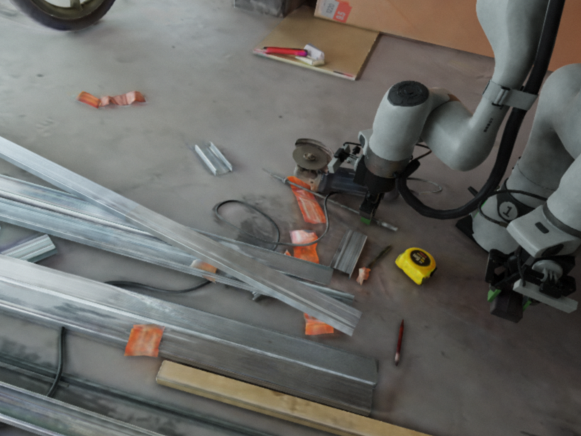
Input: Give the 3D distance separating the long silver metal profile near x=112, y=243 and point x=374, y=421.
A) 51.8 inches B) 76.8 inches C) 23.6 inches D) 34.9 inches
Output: C
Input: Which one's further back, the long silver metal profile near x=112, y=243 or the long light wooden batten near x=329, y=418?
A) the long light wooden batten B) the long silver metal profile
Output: B
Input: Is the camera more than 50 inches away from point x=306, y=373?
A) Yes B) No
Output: B
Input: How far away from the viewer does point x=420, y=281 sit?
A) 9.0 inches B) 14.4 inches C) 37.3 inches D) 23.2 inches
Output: C
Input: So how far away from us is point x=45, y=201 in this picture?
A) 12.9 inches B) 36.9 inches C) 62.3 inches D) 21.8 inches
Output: B
